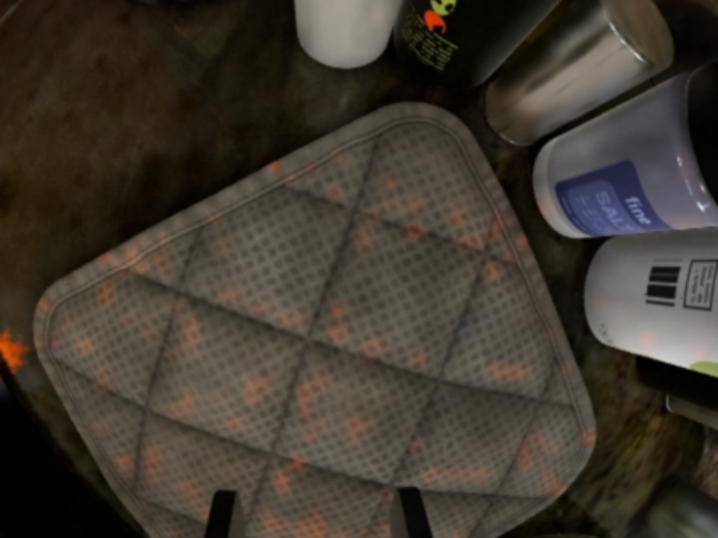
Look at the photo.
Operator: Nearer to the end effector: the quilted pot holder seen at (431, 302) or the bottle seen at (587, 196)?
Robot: quilted pot holder
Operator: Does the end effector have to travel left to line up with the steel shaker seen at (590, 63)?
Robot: No.
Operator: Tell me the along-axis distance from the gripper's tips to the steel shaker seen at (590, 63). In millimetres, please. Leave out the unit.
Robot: 23
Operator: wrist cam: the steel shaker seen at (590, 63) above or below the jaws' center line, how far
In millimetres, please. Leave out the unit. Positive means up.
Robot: 123
